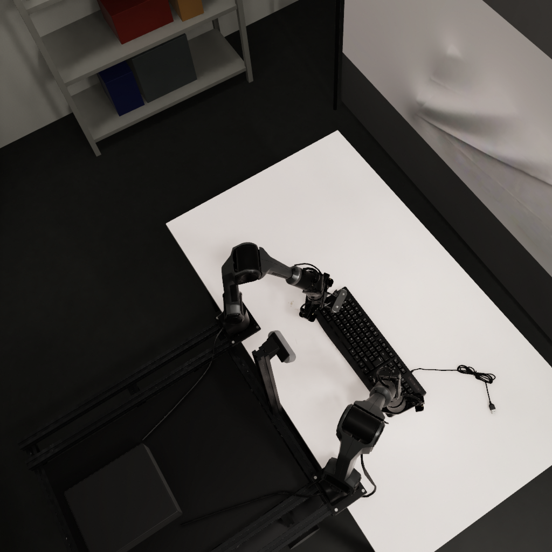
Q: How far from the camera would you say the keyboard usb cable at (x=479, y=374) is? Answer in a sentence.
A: By my estimate, the keyboard usb cable at (x=479, y=374) is 184 cm from the camera.
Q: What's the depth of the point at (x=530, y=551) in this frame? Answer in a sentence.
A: The distance from the camera to the point at (x=530, y=551) is 228 cm.
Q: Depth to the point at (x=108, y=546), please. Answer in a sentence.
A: Looking through the camera, the point at (x=108, y=546) is about 163 cm away.
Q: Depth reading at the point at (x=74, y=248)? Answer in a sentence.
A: The depth of the point at (x=74, y=248) is 307 cm.
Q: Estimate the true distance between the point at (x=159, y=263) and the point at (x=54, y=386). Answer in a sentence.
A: The point at (x=159, y=263) and the point at (x=54, y=386) are 77 cm apart.
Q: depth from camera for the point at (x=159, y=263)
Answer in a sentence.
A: The distance between the lens and the point at (x=159, y=263) is 299 cm.
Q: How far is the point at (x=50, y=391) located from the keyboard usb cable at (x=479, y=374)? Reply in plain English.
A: Straight-line distance, the point at (x=50, y=391) to the keyboard usb cable at (x=479, y=374): 191 cm.
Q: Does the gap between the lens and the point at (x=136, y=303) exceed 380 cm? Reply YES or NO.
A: NO
